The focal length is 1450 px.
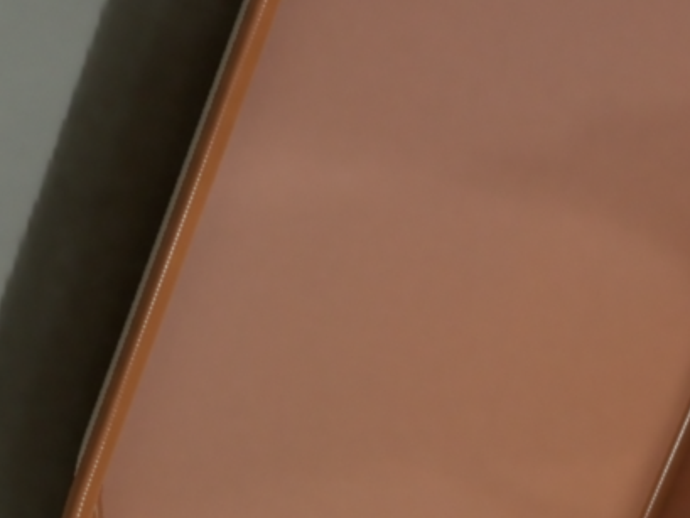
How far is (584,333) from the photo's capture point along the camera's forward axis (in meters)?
0.39

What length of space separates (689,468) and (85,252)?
0.693 feet

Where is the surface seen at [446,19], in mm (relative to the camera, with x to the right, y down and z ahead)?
(23, -54, 332)

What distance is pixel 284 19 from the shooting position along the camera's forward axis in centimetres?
30.7

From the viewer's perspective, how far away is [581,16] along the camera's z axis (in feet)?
1.17

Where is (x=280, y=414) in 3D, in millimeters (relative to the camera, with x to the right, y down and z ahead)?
(-15, 36, 339)

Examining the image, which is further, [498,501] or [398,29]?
[498,501]

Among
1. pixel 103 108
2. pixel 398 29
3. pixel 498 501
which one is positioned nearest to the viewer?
pixel 103 108

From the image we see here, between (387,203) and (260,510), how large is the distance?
79mm

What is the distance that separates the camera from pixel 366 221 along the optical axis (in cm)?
33.7

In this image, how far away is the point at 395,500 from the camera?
370 millimetres

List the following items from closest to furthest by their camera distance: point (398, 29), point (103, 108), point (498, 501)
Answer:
point (103, 108)
point (398, 29)
point (498, 501)

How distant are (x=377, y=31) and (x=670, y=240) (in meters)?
0.12

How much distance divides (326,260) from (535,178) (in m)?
0.06

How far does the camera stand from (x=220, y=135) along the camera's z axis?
0.883 ft

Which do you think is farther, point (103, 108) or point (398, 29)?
point (398, 29)

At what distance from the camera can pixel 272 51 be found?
12.10 inches

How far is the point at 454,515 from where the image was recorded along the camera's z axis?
0.39 metres

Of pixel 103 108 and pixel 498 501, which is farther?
pixel 498 501

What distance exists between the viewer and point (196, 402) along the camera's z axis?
32.4cm

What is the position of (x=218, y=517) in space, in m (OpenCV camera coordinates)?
(-0.030, 0.061, 0.338)

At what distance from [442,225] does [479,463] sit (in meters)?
0.07

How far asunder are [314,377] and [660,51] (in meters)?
0.12
